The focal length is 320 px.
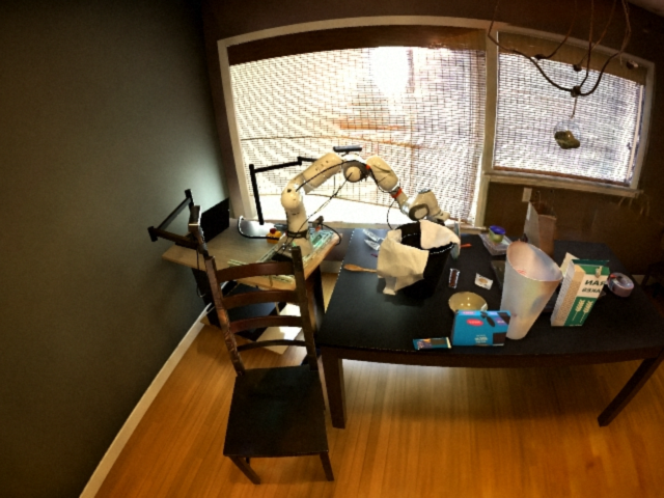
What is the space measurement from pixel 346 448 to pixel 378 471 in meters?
0.219

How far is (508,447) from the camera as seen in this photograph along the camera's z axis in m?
1.297

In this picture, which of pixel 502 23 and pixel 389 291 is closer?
pixel 389 291

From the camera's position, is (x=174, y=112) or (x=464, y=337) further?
(x=174, y=112)

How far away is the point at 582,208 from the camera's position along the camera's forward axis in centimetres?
202.1

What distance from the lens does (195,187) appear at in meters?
2.203

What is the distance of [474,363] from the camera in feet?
3.615

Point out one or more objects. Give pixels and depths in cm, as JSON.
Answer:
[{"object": "tall translucent white bin", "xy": [525, 284], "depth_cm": 91.5}, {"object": "brown paper bag", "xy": [544, 224], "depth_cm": 140.9}, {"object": "food box", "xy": [584, 296], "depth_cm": 97.7}, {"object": "white towel", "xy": [438, 233], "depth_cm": 133.3}, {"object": "dark chair", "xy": [270, 403], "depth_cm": 126.3}]

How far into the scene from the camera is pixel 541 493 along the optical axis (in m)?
1.012

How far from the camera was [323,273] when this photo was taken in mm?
2891

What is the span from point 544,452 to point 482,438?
390 millimetres

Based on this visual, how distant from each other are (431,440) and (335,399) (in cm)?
60.6

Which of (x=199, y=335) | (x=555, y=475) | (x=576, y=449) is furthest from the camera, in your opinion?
(x=199, y=335)

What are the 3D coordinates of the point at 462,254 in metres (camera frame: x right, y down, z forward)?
(0.710, 0.031, 1.623)

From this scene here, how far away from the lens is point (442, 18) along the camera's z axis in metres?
1.610

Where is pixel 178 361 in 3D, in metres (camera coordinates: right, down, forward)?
(-1.119, 0.823, 2.024)

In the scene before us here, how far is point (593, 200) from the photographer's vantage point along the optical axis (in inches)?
77.13

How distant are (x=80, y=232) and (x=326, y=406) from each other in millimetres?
1661
